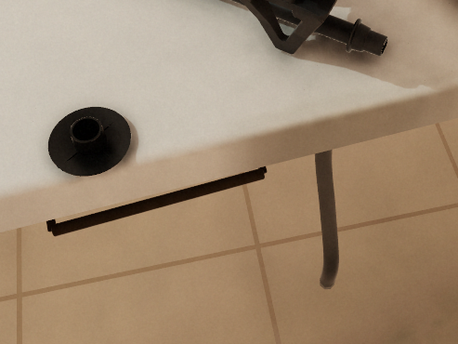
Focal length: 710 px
[request] Confirm or deny: the black round cap is wider than 0.04 meters.
[reply] yes
[request] Quick one: depth of the black round cap (meters)? Answer in a sentence.
[reply] The image puts the black round cap at a depth of 0.431 meters.
